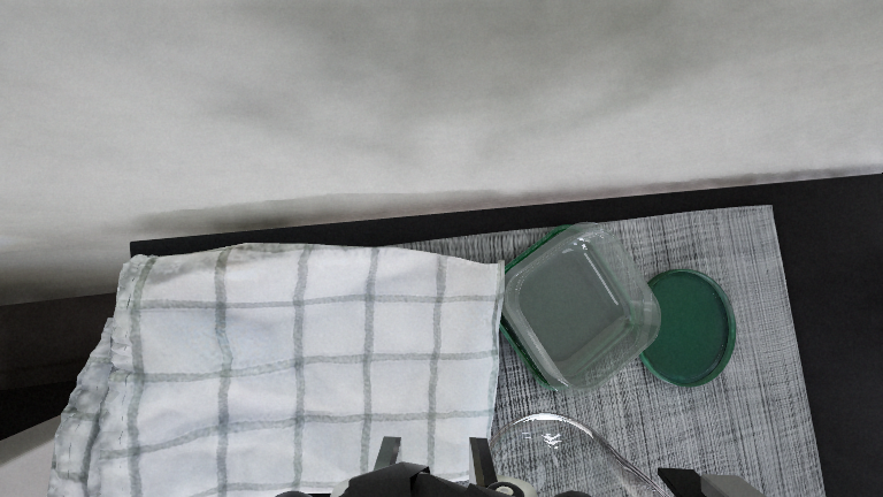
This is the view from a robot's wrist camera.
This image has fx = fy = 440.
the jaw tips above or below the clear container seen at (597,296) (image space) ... Below.
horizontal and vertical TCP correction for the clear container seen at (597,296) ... Right by 110 millimeters; up by 50 millimeters.
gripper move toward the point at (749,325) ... Right by 240 millimeters; up by 24 millimeters; forward by 166 millimeters.
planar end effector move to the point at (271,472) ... Left by 92 millimeters; down by 40 millimeters.
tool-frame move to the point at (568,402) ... Right by 89 millimeters; down by 22 millimeters; forward by 125 millimeters.
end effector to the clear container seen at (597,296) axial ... 130 millimeters.
